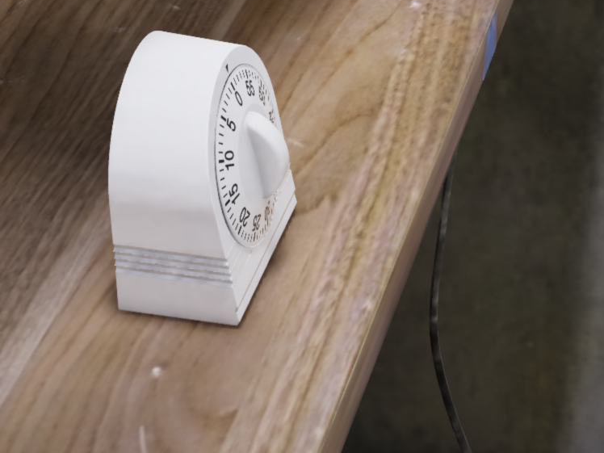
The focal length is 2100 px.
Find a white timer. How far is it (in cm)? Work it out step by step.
Position in the image: (187, 206)
Edge pixels: (183, 318), (221, 41)
Size in pixels = sqrt((221 - 183)^2 + (318 - 41)^2) = 280 px
Physical size: about 9.9 cm
Distance from the camera = focal length * physical size / size in pixels = 2100 * 9.9 / 280 = 74.2 cm
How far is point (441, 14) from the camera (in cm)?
92.8
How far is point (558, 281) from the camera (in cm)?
175.9
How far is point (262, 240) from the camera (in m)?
0.759
